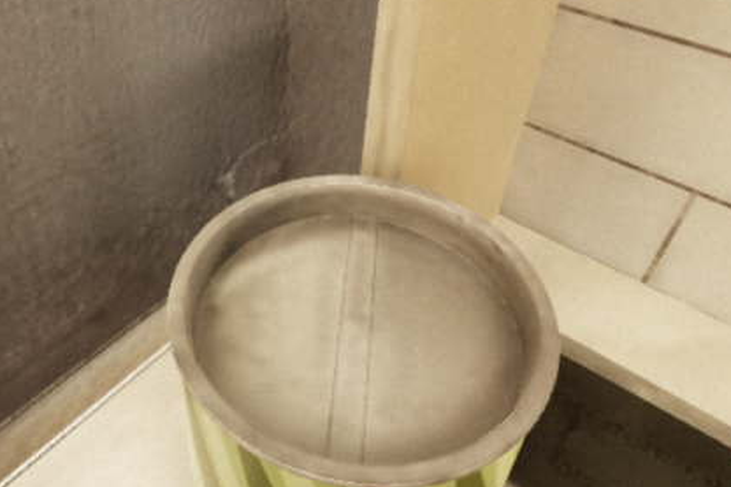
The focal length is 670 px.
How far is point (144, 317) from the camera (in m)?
0.163
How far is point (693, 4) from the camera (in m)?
0.155
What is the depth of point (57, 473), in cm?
15.0
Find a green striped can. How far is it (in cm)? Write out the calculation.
Location: (357, 424)
Opposite edges: (179, 377), (557, 377)
Size in pixels = 557 - 179 = 378 px
True size ≈ 5.8 cm
Distance from the camera = focal length * true size / size in pixels = 670 * 5.8 / 378 = 10.3 cm
